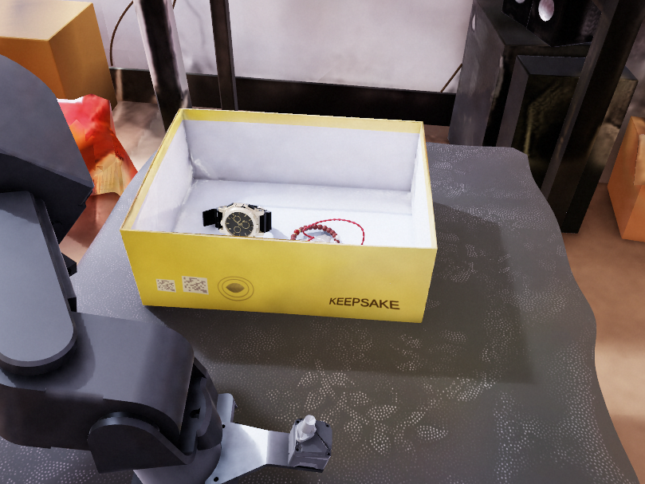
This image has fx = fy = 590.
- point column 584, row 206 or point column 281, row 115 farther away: Point column 584, row 206.
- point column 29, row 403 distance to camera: 31 cm.
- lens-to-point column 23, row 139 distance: 41 cm.
